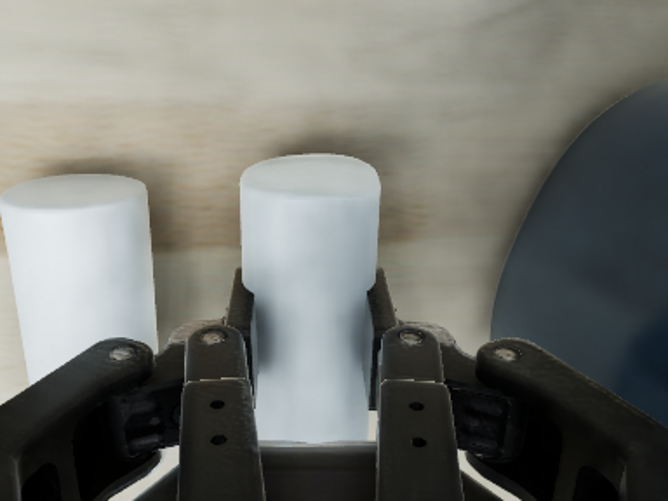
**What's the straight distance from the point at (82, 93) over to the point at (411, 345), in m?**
0.104

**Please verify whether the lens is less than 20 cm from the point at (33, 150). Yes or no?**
Yes

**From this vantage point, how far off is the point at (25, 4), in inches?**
6.1

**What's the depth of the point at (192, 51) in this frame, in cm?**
16.8

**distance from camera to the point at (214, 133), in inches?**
7.0

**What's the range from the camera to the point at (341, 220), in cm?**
15.1

